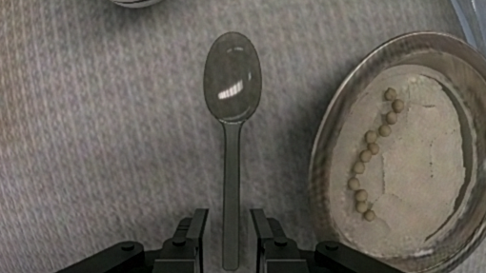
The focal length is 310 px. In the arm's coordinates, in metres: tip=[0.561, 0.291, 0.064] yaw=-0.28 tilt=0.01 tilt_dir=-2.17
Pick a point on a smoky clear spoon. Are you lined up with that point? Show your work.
Smoky clear spoon: pixel (228, 54)
Going straight down, the gripper lands at: (229, 217)
Error right in the picture: about 0.000 m
Error up in the picture: about 0.086 m
Picture right, in the arm's axes = (cos(yaw), sin(yaw)) = (cos(-0.28), sin(-0.28)) = (0.961, -0.276)
Picture up, in the arm's axes = (-sin(yaw), cos(yaw)) = (0.276, 0.961)
Move = error right * picture right + error up * picture up = 0.000 * (0.961, -0.276) + 0.086 * (0.276, 0.961) = (0.024, 0.083) m
Target = tip + move = (0.561, 0.291) + (0.024, 0.083) = (0.585, 0.374) m
Length of the move = sqrt(0.024^2 + 0.083^2) = 0.086 m
Lined up (within 0.02 m)? 0.086 >= 0.02, so no
